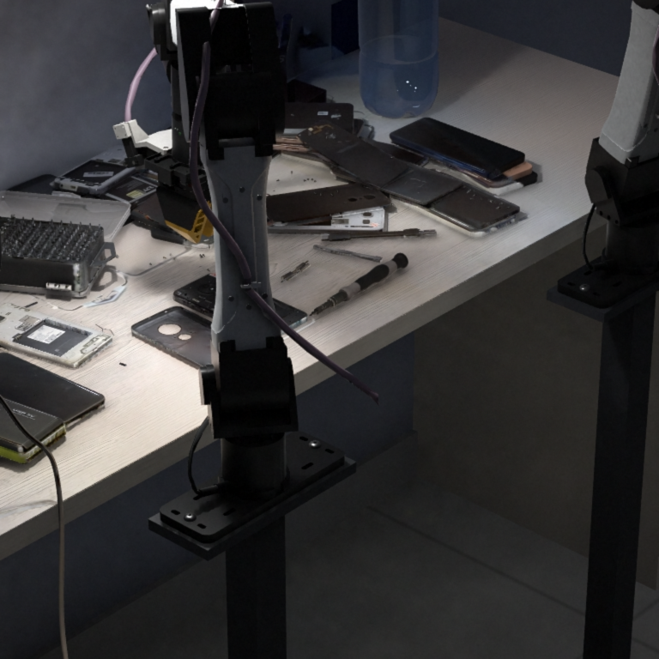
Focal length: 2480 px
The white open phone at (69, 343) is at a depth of 2.66 m.
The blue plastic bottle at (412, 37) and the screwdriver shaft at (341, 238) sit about 0.36 m from each other.
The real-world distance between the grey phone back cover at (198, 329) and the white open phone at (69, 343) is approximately 0.14 m.
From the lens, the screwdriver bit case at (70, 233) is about 2.80 m away.
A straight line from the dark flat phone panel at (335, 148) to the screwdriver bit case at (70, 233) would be 0.38 m long.
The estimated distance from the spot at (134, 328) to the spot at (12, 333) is 0.13 m.
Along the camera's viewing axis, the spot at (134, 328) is 2.69 m out.
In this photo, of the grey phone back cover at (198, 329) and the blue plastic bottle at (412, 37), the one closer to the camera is the grey phone back cover.
